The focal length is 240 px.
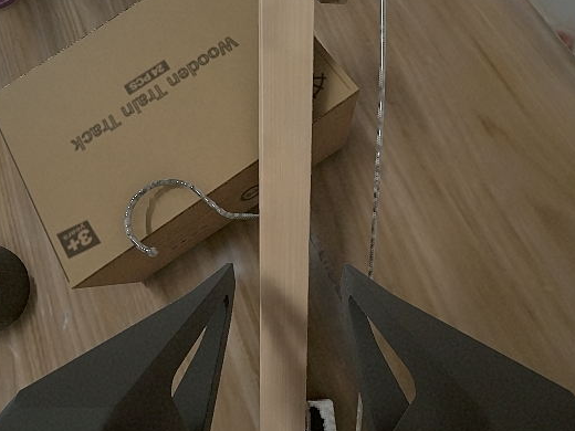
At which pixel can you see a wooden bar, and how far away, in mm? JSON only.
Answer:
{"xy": [288, 332], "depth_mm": 132}

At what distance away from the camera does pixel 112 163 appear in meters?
0.146

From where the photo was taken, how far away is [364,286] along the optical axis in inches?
3.26

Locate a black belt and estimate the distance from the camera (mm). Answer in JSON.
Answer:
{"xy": [6, 308], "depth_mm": 185}

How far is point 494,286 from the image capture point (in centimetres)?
17.0

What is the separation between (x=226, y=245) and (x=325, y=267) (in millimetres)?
83

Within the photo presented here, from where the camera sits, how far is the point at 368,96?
0.215m

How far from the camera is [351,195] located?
196mm

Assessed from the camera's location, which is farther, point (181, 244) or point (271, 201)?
point (181, 244)

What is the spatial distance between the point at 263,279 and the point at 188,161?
0.267 ft

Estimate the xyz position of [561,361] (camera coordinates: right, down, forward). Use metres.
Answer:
(0.185, 0.100, 0.155)

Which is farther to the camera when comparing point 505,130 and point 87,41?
point 505,130

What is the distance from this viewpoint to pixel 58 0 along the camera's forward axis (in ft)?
0.912

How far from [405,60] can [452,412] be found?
25.7 centimetres

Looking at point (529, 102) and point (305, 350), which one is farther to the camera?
point (529, 102)

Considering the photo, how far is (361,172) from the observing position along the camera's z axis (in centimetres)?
20.0

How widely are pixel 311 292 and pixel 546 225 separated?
180 mm

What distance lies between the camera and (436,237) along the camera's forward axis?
0.182 metres

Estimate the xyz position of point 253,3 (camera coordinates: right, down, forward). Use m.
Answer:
(-0.022, -0.133, 0.163)
